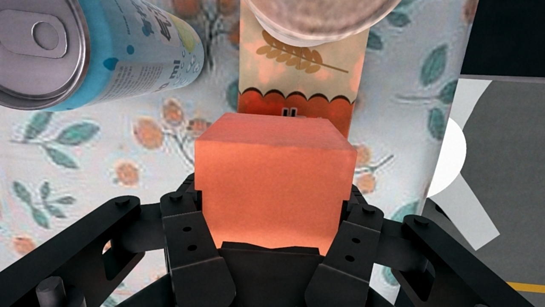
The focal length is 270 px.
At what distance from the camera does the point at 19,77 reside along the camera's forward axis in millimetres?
94

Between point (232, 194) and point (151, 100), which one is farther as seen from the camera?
point (151, 100)

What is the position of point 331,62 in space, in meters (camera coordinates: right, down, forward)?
(0.041, -0.063, 0.184)

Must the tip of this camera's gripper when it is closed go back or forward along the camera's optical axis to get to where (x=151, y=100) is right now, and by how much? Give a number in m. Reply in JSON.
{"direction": "forward", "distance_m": 0.088}

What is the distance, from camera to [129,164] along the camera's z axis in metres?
0.258

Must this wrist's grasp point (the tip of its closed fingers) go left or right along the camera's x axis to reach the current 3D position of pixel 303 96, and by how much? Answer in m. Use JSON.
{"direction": "right", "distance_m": 0.023}

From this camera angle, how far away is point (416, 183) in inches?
10.22

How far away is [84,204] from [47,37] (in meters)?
0.234

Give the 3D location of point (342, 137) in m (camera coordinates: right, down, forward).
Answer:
(0.034, -0.008, 0.129)

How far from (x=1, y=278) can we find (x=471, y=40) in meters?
0.469

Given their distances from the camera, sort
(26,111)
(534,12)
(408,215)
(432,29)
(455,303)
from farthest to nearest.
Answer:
(534,12), (26,111), (432,29), (408,215), (455,303)

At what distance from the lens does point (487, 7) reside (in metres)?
0.327

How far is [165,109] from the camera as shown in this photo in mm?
241

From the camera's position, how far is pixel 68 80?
0.094 meters

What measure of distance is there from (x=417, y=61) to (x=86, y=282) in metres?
0.258

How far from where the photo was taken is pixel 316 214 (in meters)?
0.118

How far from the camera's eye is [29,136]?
0.250 metres

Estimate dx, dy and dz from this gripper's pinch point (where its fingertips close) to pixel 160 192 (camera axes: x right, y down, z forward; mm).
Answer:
(-113, 21, 116)

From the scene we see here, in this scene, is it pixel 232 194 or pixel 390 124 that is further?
pixel 390 124

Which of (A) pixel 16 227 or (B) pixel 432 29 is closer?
(B) pixel 432 29

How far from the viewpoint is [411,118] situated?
9.45 inches

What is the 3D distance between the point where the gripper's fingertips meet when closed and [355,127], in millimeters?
127

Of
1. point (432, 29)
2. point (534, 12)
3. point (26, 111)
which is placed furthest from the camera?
point (534, 12)

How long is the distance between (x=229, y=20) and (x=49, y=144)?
0.677 ft

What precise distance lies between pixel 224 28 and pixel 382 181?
0.201 metres

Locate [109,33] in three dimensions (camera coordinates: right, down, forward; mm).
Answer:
(-58, -43, 95)

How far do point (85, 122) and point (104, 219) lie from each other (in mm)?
202
